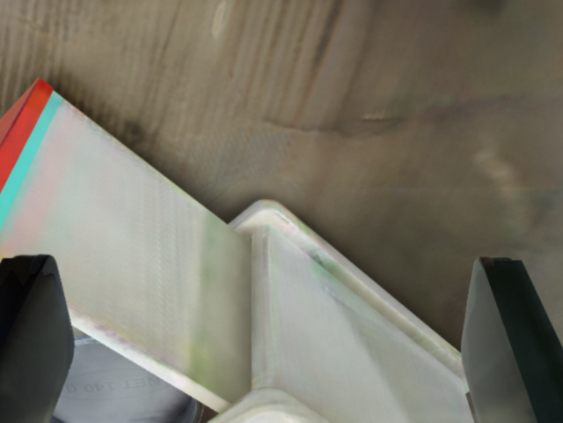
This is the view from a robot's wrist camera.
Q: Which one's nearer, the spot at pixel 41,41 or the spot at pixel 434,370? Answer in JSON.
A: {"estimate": "spot at pixel 41,41"}
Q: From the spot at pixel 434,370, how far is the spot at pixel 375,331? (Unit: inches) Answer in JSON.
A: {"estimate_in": 1.7}
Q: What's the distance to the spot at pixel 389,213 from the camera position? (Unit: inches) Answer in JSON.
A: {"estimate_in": 11.7}
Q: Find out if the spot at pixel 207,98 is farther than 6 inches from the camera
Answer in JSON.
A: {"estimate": true}
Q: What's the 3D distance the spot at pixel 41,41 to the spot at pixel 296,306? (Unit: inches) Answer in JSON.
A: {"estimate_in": 5.1}
